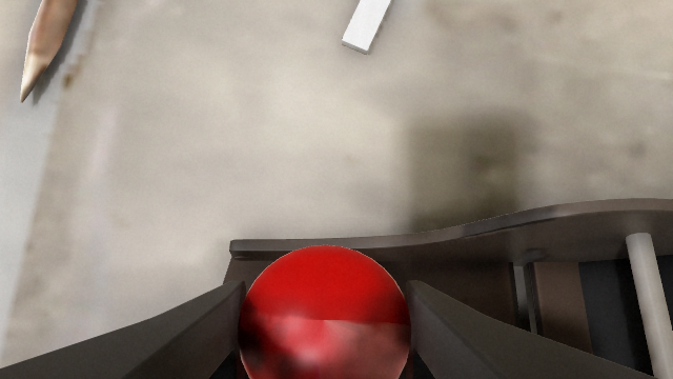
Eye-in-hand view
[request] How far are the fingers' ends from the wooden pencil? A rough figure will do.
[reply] Measured at the fingertips, my distance to the wooden pencil is 10 centimetres.
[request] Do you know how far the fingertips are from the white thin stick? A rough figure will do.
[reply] From the end effector fingertips to the white thin stick it is 8 centimetres.
